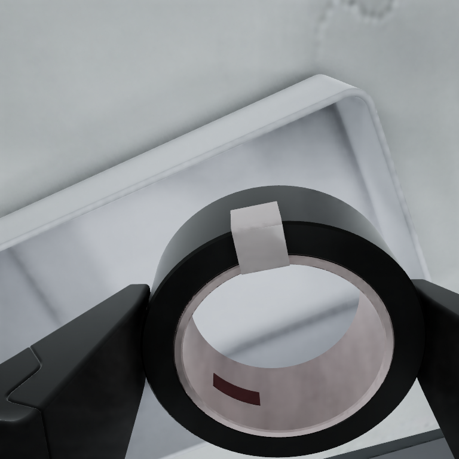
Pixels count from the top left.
the black tape roll distance from lens: 8.7 cm
the black tape roll physical width: 5.3 cm
